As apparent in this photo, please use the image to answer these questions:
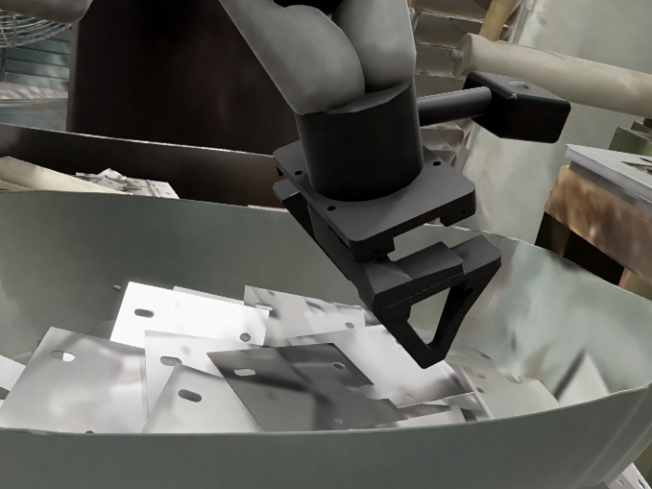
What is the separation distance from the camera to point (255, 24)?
0.976ft

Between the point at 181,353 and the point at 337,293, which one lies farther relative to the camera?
the point at 337,293

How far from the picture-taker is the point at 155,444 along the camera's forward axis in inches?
9.24

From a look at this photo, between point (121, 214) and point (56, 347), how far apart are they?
0.12 m

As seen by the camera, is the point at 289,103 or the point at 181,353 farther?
the point at 181,353

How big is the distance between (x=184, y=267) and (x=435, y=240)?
7.80 inches

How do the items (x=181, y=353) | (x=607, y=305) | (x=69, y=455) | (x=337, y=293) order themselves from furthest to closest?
1. (x=337, y=293)
2. (x=607, y=305)
3. (x=181, y=353)
4. (x=69, y=455)

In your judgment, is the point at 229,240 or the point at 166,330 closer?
the point at 166,330

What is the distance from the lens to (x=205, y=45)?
3.896 ft

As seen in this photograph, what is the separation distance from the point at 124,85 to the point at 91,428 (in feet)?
3.19

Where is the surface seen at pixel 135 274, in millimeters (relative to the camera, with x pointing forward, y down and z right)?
(474, 20, -128)

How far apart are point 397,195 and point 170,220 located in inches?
7.77

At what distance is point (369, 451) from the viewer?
268mm

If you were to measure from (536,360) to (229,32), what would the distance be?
86.1 cm

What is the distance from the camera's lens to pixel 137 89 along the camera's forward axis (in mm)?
1206

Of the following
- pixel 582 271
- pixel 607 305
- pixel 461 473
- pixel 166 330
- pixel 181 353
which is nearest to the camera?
pixel 461 473

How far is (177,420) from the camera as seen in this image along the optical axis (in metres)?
0.32

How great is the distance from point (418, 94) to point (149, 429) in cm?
144.8

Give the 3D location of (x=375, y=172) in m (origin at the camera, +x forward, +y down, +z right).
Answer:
(0.317, -0.032, 0.022)

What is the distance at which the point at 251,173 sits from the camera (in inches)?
29.85

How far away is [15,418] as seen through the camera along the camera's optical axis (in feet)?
1.04

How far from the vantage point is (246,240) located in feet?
1.62

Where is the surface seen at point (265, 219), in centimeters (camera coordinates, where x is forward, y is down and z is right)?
(49.2, -1.7, -4.2)
